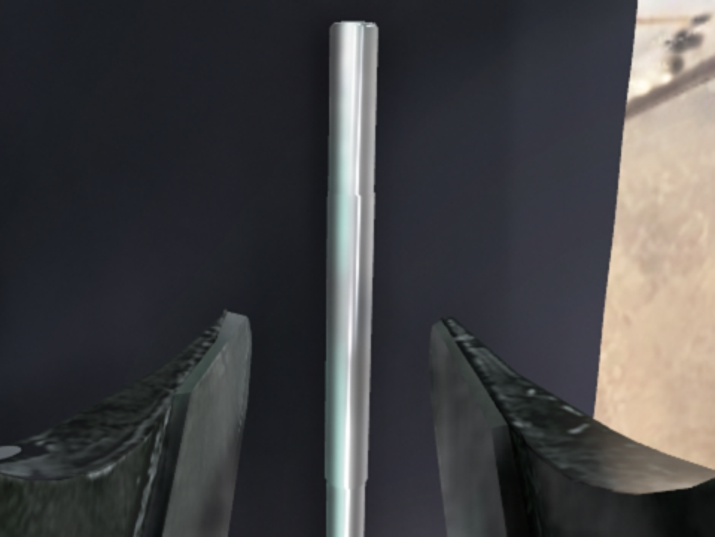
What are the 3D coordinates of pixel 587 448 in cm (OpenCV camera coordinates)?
(2.6, 2.1, 8.1)

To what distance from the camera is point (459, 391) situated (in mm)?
113

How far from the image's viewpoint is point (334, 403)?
16.0 centimetres

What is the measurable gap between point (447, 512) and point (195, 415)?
56 millimetres

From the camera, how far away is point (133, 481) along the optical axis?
79mm

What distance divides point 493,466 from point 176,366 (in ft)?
0.171

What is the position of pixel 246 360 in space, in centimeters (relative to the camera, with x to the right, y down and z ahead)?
(-2.4, 1.9, 14.7)

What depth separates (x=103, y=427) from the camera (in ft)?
0.283

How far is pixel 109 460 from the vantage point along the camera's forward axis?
0.239ft

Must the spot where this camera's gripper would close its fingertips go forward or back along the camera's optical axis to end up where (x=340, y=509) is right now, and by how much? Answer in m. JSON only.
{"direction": "forward", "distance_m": 0.022}

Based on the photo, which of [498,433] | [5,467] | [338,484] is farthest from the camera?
[338,484]

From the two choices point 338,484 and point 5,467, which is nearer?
point 5,467

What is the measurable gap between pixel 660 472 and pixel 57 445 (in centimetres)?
6.5

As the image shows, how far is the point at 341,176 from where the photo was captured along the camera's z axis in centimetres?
14.7

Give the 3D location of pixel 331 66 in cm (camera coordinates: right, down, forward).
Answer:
(-0.5, -4.2, 14.4)

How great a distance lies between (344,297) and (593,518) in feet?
0.310

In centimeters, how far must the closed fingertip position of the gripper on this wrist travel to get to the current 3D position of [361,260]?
1.4

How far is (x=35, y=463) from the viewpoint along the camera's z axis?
7.1 cm

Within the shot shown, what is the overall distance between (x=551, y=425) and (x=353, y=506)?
0.089 meters

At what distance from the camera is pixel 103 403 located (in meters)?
0.094

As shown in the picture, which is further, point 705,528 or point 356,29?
point 356,29

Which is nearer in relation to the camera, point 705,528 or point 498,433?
point 705,528

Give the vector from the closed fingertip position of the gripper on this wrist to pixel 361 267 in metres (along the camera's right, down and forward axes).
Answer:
(0.005, -0.009, 0.007)

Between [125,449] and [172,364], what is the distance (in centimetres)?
3.4

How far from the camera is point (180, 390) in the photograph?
0.098m

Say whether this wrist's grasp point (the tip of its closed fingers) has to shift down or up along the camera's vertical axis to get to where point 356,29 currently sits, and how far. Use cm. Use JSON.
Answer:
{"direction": "up", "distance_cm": 5.7}

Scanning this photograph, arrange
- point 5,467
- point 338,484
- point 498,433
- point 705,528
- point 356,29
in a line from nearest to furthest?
point 705,528, point 5,467, point 498,433, point 356,29, point 338,484
